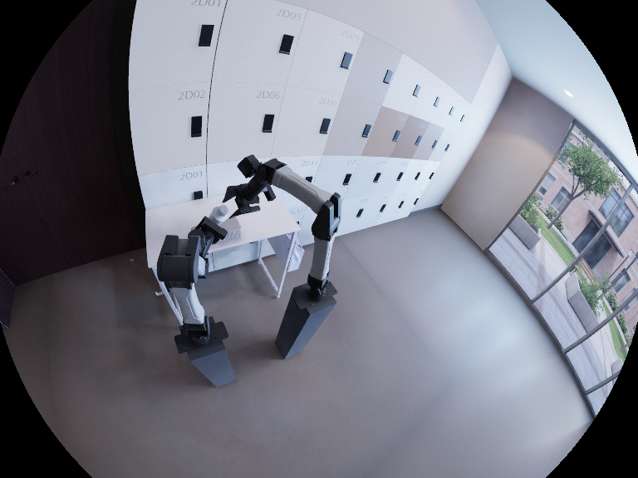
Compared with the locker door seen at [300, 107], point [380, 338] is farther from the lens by 0.58 meters.
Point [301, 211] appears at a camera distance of 1.79 meters.
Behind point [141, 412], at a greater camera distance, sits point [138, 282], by 0.60 meters.
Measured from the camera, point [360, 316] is 1.80 meters away.
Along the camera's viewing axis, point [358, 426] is 1.15 meters out.
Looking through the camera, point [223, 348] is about 0.68 meters away.
